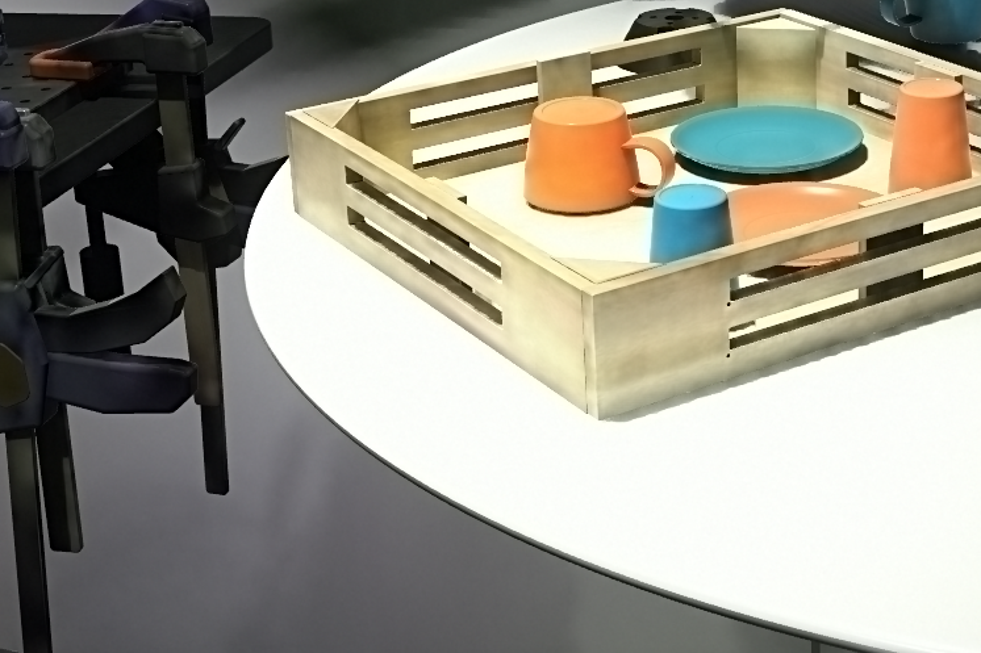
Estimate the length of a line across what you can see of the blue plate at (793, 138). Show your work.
Physical size ≈ 9.9 cm
Opposite edges: (669, 139), (862, 139)
Size in the image = 862 - 669 = 193 px
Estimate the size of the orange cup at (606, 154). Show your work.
Physical size ≈ 7.1 cm
Opposite edges: (526, 154), (673, 154)
Size in the image = 673 - 526 = 147 px
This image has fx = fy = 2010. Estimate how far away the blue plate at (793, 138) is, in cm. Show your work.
Distance = focal length · physical size / size in the image = 2010 · 9.9 / 193 = 103.1 cm
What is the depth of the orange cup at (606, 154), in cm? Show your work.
Distance = focal length · physical size / size in the image = 2010 · 7.1 / 147 = 97.1 cm
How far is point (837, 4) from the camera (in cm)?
131.4
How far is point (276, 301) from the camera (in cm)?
87.8
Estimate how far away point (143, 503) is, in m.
2.348
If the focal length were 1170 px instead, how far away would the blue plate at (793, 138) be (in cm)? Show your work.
Distance = focal length · physical size / size in the image = 1170 · 9.9 / 193 = 60.0 cm
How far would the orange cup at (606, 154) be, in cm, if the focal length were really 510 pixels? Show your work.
Distance = focal length · physical size / size in the image = 510 · 7.1 / 147 = 24.6 cm
